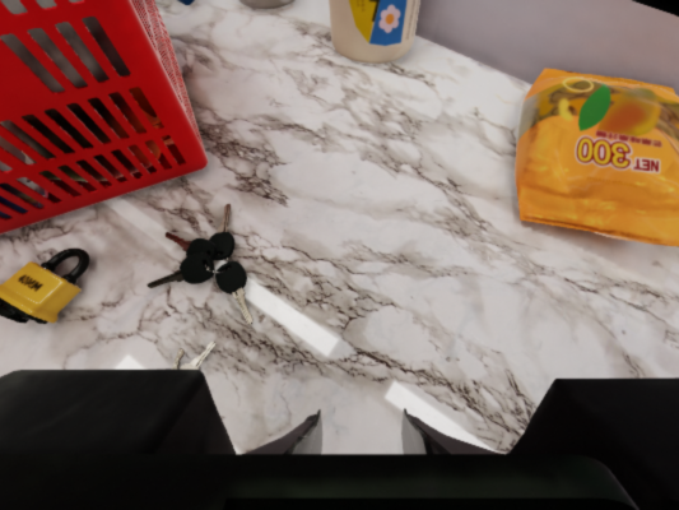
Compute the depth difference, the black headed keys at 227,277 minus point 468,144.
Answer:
-5.9 centimeters
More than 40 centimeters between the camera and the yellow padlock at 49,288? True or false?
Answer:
false
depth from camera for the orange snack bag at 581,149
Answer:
27.0 centimeters
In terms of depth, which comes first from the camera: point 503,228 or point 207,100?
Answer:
point 503,228
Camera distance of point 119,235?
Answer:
32.8 centimeters
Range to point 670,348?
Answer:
24.4 centimeters
